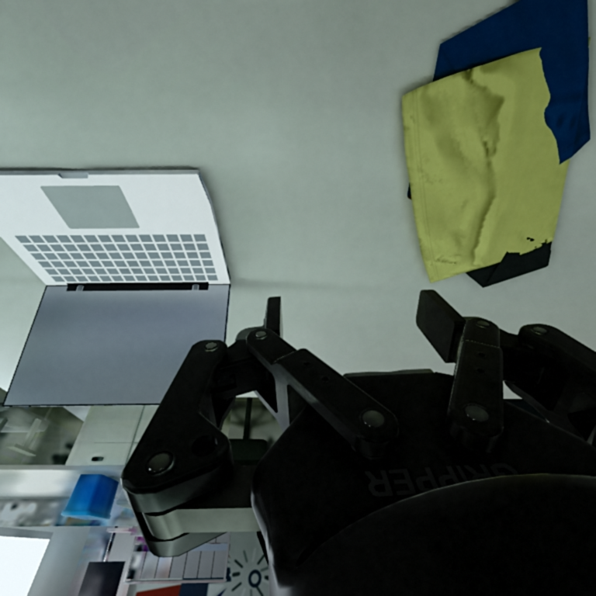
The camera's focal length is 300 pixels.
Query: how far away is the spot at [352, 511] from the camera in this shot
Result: roughly 60 mm
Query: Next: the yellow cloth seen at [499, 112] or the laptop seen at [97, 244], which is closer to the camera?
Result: the yellow cloth
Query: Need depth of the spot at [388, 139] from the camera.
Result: roughly 434 mm
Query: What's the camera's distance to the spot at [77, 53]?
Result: roughly 356 mm
